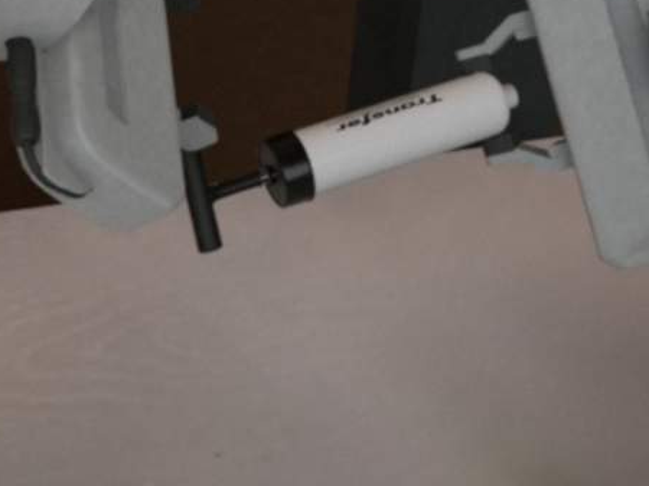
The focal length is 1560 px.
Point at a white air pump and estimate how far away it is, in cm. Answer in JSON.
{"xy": [352, 150], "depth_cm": 79.4}
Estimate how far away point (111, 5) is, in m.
0.676
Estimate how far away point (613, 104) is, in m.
0.799
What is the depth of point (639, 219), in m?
0.800
